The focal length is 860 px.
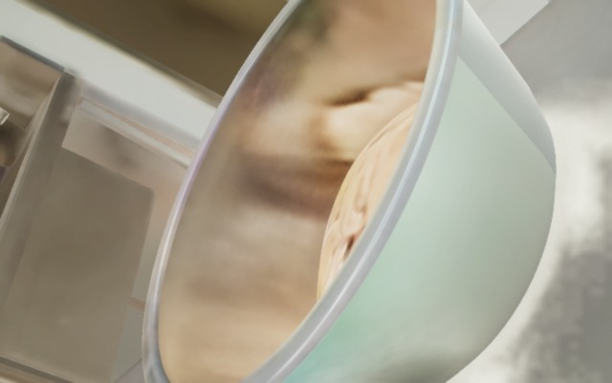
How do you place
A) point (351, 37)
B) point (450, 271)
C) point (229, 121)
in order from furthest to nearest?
1. point (229, 121)
2. point (351, 37)
3. point (450, 271)

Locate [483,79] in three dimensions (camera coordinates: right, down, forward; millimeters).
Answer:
(48, -30, 234)

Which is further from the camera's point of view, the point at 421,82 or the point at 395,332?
the point at 421,82

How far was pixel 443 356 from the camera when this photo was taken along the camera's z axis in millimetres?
249

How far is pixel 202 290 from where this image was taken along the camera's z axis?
1.101 ft

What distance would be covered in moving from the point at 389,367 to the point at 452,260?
37 mm

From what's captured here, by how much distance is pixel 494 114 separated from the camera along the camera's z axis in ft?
0.773

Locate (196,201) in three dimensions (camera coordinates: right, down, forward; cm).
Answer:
(-4.5, 0.4, 35.3)

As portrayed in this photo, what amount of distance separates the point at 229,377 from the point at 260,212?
83 millimetres

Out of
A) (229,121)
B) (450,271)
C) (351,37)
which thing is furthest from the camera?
(229,121)

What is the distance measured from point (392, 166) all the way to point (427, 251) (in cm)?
8.8

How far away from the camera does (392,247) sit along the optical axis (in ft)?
0.701

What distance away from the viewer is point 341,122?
1.170ft

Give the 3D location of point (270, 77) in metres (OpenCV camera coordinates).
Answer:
(-0.015, -0.047, 0.353)

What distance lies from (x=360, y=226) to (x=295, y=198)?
6.1cm

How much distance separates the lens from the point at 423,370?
250 millimetres

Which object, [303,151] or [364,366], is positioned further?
[303,151]

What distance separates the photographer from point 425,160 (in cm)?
20.3

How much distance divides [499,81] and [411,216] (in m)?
0.055

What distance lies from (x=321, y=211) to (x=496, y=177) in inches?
5.39

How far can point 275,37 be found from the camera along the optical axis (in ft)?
1.133

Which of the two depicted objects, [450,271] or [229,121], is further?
[229,121]

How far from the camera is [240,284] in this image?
34.3 cm
